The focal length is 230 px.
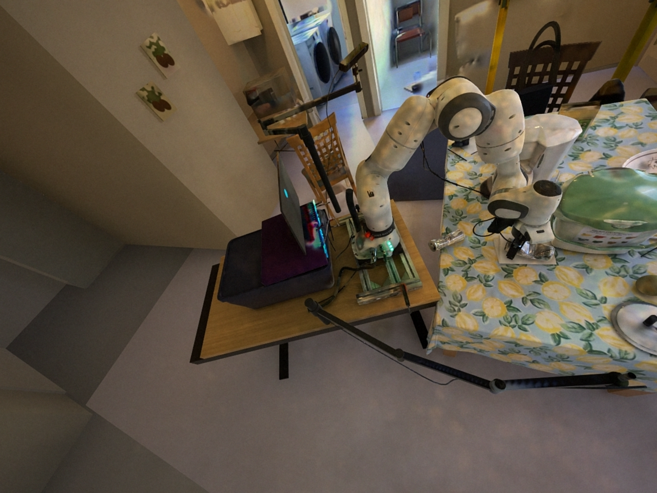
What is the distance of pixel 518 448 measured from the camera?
113.5 centimetres

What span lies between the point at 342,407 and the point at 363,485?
14.23 inches

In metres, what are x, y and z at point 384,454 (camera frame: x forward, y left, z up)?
(1.282, -0.311, -1.163)

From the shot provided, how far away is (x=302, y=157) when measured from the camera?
1.94m

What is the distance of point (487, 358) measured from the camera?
4.524 ft

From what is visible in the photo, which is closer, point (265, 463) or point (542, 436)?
point (542, 436)

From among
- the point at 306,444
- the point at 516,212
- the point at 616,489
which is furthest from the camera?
the point at 306,444

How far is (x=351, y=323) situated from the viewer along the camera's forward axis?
1002mm

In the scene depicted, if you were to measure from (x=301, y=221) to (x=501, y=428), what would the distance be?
148.3cm

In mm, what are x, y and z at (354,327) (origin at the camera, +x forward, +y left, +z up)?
(758, -86, -269)

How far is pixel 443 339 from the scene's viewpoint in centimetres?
100.0

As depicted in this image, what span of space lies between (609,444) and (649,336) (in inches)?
32.53

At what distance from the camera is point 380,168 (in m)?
0.77

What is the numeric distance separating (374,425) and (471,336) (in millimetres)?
907

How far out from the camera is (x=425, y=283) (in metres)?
0.96

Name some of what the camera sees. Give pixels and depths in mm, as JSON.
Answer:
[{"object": "laptop", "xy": [283, 243], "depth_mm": 1025}, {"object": "chair", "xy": [590, 50], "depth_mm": 1315}]

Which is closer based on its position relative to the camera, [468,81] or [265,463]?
[468,81]

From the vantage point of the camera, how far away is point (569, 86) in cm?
145.2
